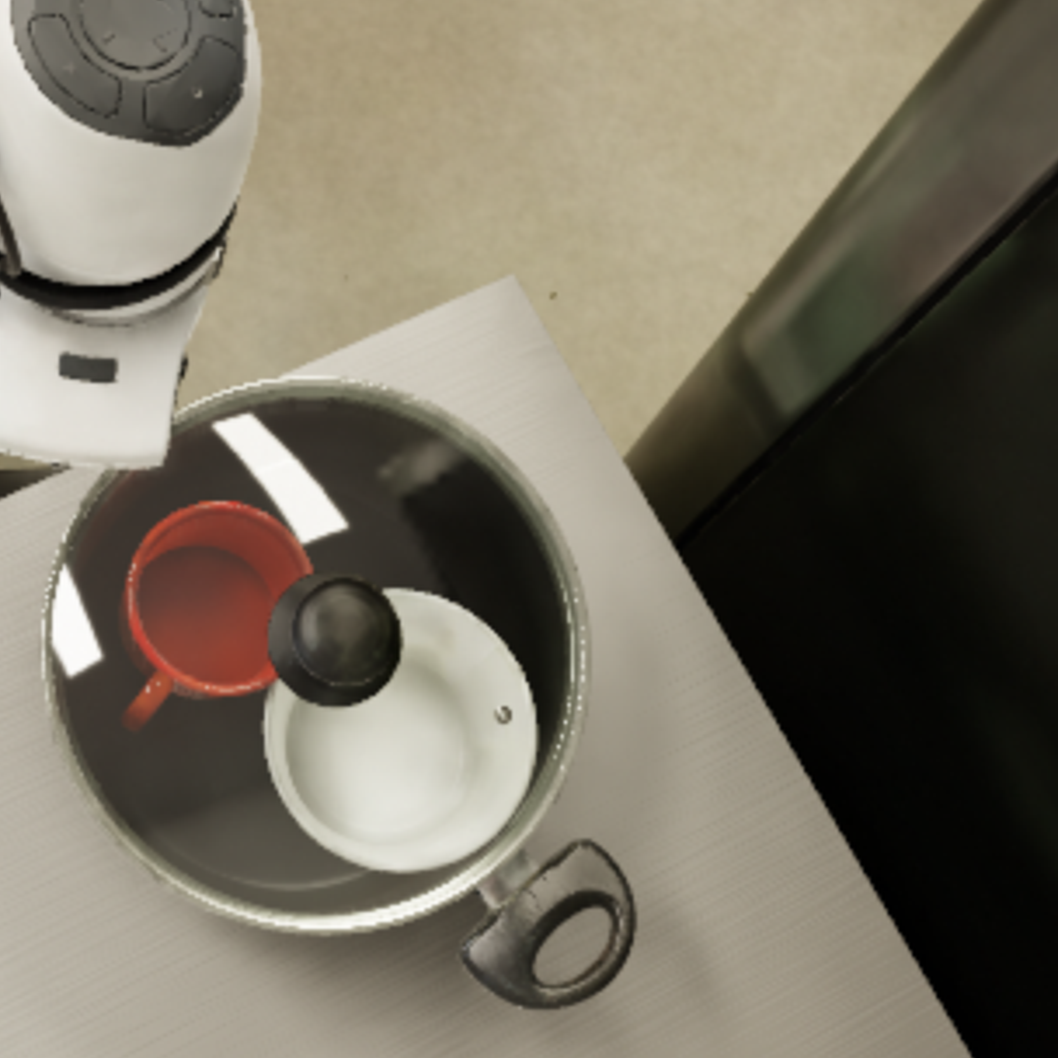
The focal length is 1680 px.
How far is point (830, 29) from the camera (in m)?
2.16
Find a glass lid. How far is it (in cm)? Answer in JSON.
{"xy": [220, 722], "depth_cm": 71.1}
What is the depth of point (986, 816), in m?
0.90
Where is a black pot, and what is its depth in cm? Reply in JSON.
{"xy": [506, 972], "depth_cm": 73.0}
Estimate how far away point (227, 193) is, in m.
0.52
